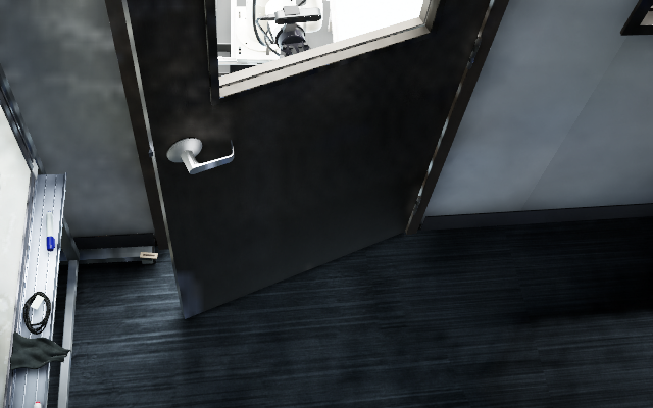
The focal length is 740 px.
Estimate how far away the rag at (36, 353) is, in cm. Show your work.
Real size ≈ 12.5 cm
Opposite edges: (12, 350), (65, 357)
Apparent size = √((65 − 12)² + (357 − 350)²) = 53 px
Distance = focal length × real size / apparent size = 740 × 12.5 / 53 = 174.5 cm
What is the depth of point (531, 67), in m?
2.163
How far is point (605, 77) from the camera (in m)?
2.243
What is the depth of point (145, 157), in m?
2.284
